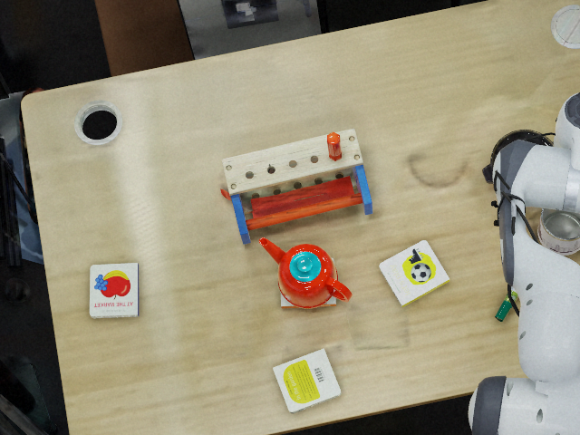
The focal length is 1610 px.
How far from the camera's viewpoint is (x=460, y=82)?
10.056ft

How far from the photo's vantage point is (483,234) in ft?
9.70

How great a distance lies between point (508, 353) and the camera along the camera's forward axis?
9.440 ft

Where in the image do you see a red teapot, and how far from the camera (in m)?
(328,289), 2.874 m

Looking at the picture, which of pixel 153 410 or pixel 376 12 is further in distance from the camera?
pixel 376 12

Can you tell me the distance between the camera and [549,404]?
88.56 inches

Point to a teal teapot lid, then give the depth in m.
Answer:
[305, 261], 2.846 m

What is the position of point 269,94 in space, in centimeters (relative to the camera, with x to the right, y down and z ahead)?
(-3.9, -23.6, 308.6)

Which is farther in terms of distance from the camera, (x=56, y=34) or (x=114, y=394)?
(x=56, y=34)

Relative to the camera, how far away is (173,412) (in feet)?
9.47

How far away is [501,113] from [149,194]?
0.68m

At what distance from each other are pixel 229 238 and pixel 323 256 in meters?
0.22

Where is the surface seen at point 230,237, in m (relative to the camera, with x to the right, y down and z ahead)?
(-0.111, 0.038, 2.992)

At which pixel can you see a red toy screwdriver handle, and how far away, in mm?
(333, 150), 2853 mm

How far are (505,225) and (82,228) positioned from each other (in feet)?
3.13

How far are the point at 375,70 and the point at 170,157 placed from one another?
0.43 metres

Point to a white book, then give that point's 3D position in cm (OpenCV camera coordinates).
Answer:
[410,281], at (22.0, 11.6, 292.3)

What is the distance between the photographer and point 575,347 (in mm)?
2232

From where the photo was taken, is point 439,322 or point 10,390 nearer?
point 439,322

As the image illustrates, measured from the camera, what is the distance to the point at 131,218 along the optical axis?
9.907 ft

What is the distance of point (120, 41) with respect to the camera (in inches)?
150.88
